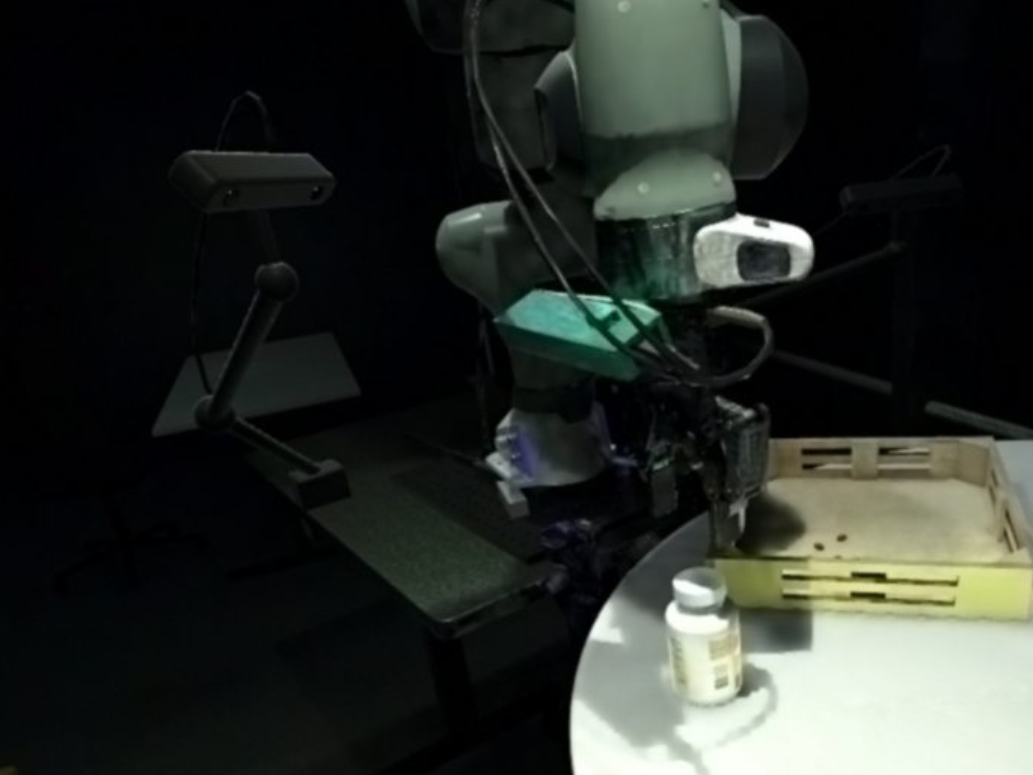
Operator: Is the breadth of the white container smaller than 4cm?
Robot: No
Operator: What depth would a depth sensor at the camera report for the white container? No need to be exact.
Robot: 59cm
Operator: Quick one: depth of the wooden tray? No need to be exact.
Robot: 83cm
Operator: how far is it the white container at (x=711, y=632) to the wooden tray at (x=979, y=523)
No need to be exact.
Robot: 39cm
